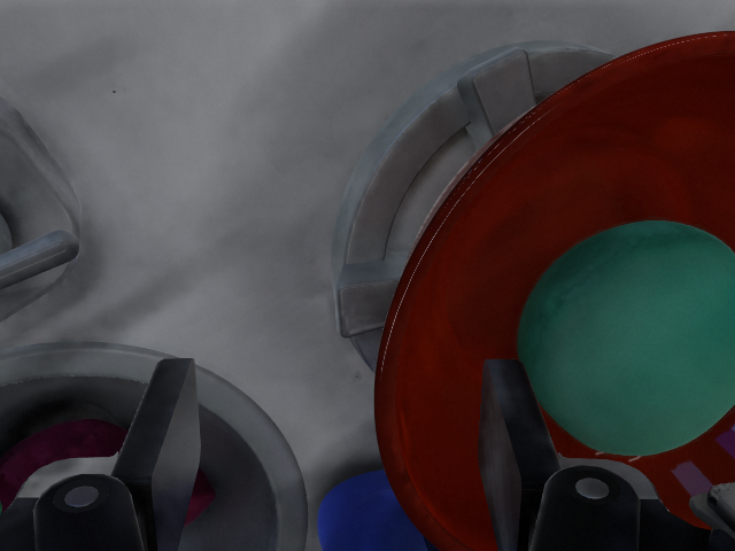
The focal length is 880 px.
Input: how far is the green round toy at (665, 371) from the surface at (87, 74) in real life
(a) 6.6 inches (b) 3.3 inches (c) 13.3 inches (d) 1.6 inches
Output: (a)
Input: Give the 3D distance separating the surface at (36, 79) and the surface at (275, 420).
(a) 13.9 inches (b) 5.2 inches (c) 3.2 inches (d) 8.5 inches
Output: (b)
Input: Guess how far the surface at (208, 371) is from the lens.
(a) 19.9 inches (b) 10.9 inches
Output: (b)
